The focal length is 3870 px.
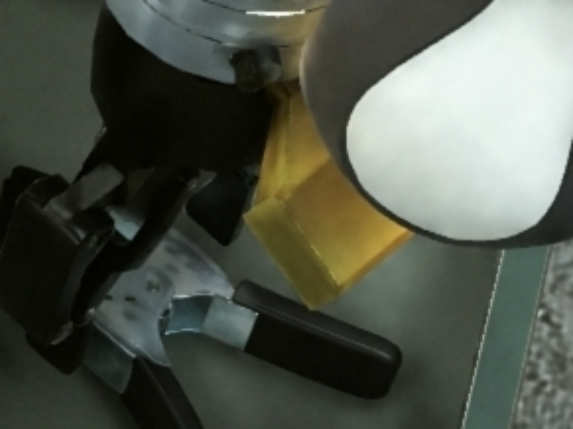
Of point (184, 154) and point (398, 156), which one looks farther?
point (184, 154)

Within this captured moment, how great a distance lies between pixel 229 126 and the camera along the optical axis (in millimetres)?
1228

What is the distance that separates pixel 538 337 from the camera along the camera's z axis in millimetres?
2258

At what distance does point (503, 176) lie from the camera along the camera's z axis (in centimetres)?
106.3

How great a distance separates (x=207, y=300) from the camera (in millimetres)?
1387

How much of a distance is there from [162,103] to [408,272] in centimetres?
21.9

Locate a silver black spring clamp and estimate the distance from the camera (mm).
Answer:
(148,378), 1334 mm

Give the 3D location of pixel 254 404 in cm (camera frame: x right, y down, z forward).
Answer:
(-1.1, 6.7, 137.0)

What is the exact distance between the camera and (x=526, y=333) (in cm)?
132.3

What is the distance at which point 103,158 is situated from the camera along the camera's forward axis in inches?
49.64

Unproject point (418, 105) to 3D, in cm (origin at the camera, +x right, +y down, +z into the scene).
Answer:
(3.6, -3.0, 105.6)

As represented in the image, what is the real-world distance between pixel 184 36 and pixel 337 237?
7.8 centimetres

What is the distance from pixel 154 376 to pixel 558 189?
30.0cm

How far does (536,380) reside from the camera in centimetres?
223.9

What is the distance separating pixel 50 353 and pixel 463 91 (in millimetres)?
319

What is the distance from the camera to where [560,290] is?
2282 millimetres
